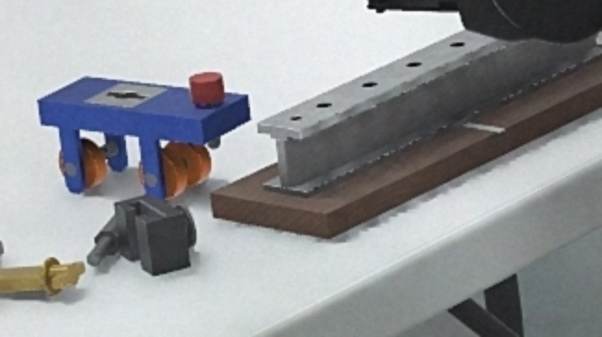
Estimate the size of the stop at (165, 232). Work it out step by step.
Real size ≈ 4.3 cm
Edges: (118, 239), (195, 229)
Apparent size = sqrt((195 - 118)^2 + (239 - 229)^2) = 78 px
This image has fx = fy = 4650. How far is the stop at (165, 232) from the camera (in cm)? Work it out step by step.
Distance = focal length * real size / apparent size = 4650 * 4.3 / 78 = 256.3 cm
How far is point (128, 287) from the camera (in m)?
2.42
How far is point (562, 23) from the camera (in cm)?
209.7
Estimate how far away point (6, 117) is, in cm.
272.6
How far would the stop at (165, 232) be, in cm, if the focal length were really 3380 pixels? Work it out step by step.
Distance = focal length * real size / apparent size = 3380 * 4.3 / 78 = 186.3 cm
